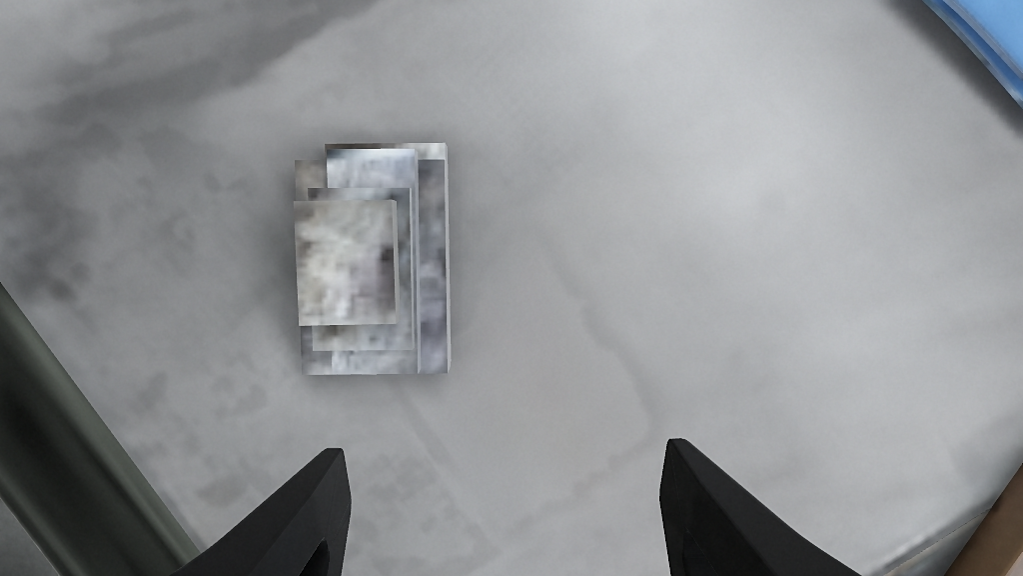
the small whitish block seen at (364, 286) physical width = 3.1 cm.
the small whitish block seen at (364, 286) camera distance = 20.0 cm.
